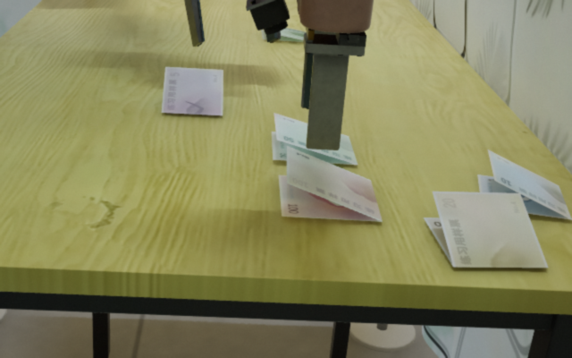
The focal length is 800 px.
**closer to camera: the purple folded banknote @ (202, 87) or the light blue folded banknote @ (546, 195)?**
the light blue folded banknote

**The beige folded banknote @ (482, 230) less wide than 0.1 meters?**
yes

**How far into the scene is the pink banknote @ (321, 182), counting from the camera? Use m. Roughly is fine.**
approx. 0.60 meters

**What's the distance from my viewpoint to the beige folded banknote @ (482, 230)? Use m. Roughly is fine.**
approx. 0.56 meters

